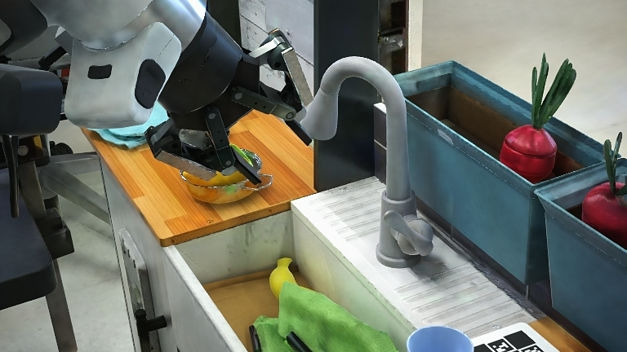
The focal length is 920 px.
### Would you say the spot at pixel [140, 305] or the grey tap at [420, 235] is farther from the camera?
That's the spot at pixel [140, 305].

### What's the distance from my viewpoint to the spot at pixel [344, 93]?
Depth: 1056 mm.

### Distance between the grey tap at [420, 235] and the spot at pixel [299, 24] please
Close to 380 mm.

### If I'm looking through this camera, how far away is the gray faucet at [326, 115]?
936 mm or so.

